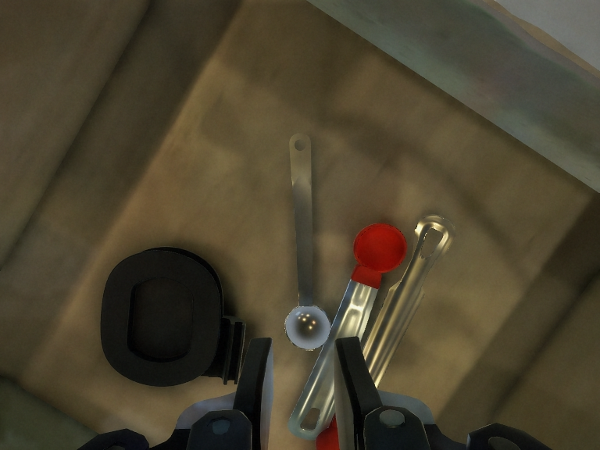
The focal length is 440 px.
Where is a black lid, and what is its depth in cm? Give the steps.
Pixel: (173, 313)
Edges: (173, 246), (173, 385)
Apparent size = 385 - 246 = 139 px
Actual size ≈ 6.4 cm
Distance from the camera = focal length * actual size / apparent size = 440 * 6.4 / 139 = 20.3 cm
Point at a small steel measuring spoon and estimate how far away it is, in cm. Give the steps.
Pixel: (300, 321)
Edges: (307, 135), (307, 350)
Apparent size = 350 - 135 = 215 px
Actual size ≈ 10.1 cm
Distance from the camera = focal length * actual size / apparent size = 440 * 10.1 / 215 = 20.7 cm
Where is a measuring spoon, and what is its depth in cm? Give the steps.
Pixel: (384, 241)
Edges: (295, 435), (390, 225)
Apparent size = sqrt((390 - 295)^2 + (435 - 225)^2) = 230 px
Actual size ≈ 11.3 cm
Distance from the camera = focal length * actual size / apparent size = 440 * 11.3 / 230 = 21.6 cm
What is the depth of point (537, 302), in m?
0.210
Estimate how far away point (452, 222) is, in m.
0.206
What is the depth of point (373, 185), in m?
0.205
